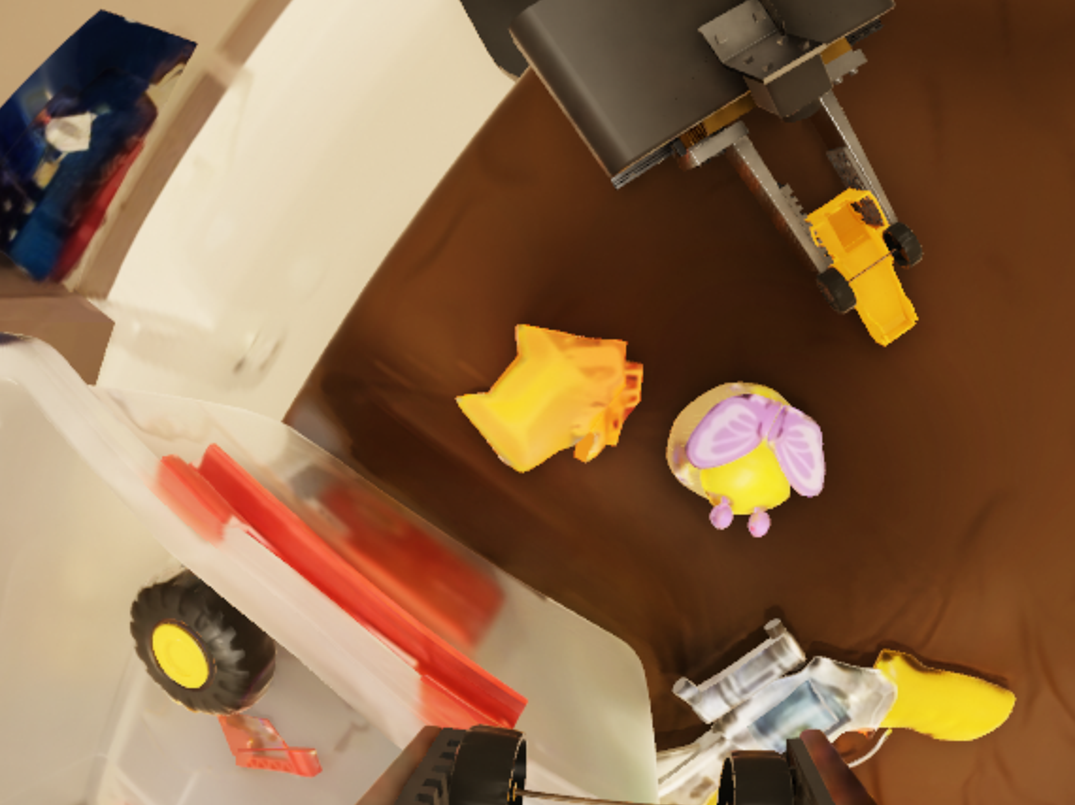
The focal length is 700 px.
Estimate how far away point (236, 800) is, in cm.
31.7
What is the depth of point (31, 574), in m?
0.21
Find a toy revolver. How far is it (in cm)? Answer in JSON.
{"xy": [823, 692], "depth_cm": 28.7}
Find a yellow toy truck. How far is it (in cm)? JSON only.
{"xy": [864, 270], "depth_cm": 28.3}
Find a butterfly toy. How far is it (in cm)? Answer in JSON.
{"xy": [717, 436], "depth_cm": 27.1}
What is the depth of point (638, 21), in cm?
24.9
